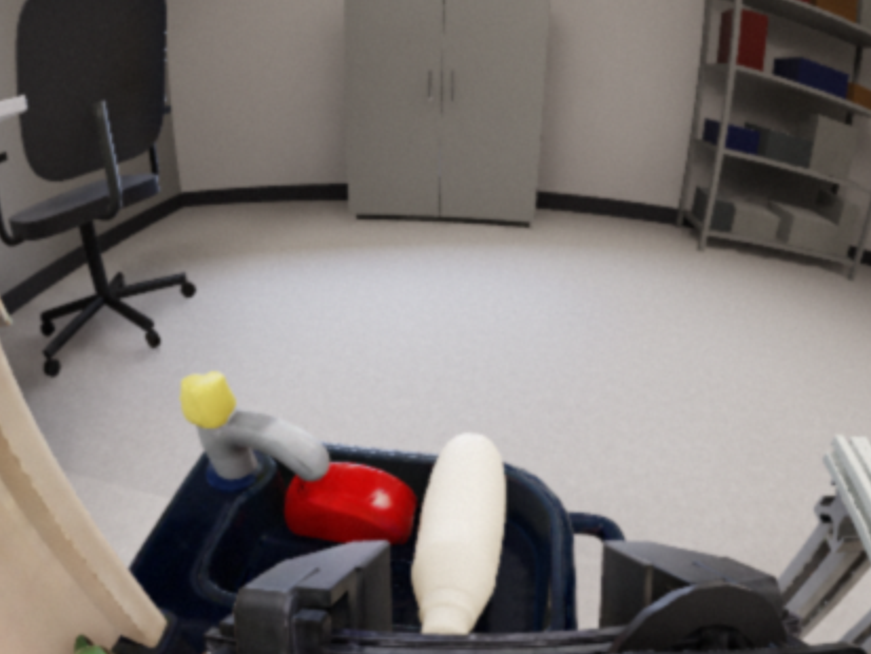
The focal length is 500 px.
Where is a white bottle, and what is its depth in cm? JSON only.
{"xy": [443, 600], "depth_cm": 13.5}
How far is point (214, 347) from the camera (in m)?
1.32
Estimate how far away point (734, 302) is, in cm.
172.5
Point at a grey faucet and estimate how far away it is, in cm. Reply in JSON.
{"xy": [226, 422], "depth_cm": 18.8}
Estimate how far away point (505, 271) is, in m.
1.83
